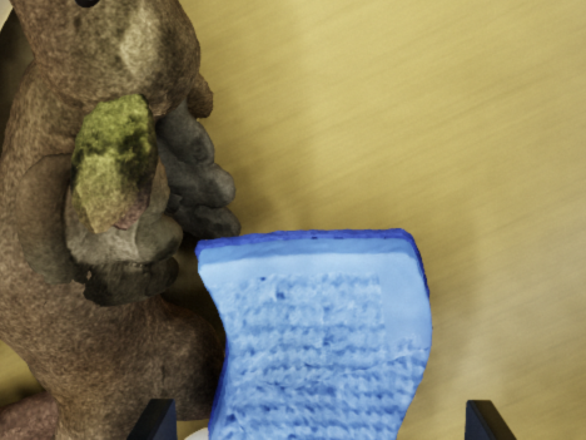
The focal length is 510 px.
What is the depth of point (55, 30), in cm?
11.7
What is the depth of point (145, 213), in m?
0.138
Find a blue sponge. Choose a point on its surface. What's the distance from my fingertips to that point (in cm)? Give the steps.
Where the fingertips would meet: at (319, 408), depth ≈ 16.2 cm
Blue sponge: at (333, 375), depth ≈ 15.5 cm
Forward = object depth - fingertip depth = 15.5 - 16.2 = -0.7 cm
Right of the fingertips ≈ 0.4 cm
Down from the fingertips ≈ -1.2 cm
Total distance = √(forward² + right² + down²) = √((-0.7)² + 0.4² + (-1.2)²) = 1.4 cm
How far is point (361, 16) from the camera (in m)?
0.187
